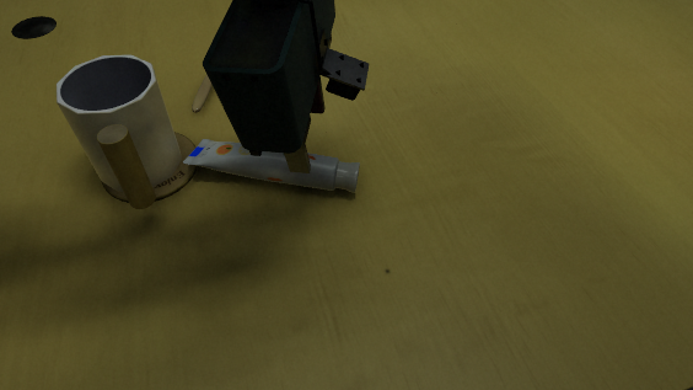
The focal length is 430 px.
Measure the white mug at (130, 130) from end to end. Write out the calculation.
True size ≈ 13.1 cm
Edges: (91, 60), (160, 182)
Apparent size = √((160 - 91)² + (182 - 60)²) = 140 px
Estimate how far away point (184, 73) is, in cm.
56.5
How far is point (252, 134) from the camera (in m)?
0.27
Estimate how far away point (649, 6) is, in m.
0.71
